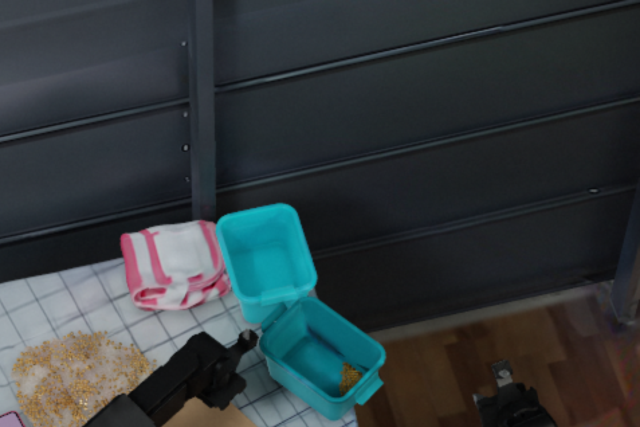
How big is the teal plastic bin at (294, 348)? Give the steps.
True size ≈ 22.9 cm
Edges: (267, 316), (371, 394)
Apparent size = √((371 − 267)² + (394 − 316)²) = 130 px
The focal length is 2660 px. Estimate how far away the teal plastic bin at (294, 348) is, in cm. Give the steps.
Distance = focal length × true size ÷ apparent size = 2660 × 22.9 ÷ 130 = 468.6 cm
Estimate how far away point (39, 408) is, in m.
4.603
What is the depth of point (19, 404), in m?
4.619
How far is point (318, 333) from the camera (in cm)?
466.0
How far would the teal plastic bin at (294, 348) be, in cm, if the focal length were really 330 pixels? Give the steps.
Distance = focal length × true size ÷ apparent size = 330 × 22.9 ÷ 130 = 58.1 cm
